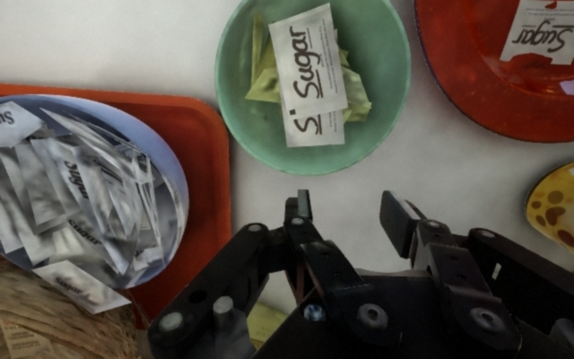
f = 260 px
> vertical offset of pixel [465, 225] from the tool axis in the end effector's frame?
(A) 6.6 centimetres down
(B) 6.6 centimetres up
A
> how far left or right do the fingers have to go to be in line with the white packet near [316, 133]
1.4 centimetres to the left
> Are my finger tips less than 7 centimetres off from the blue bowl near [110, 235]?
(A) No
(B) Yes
A
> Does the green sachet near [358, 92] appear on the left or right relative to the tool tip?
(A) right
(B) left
A
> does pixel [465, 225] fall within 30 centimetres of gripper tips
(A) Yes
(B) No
A
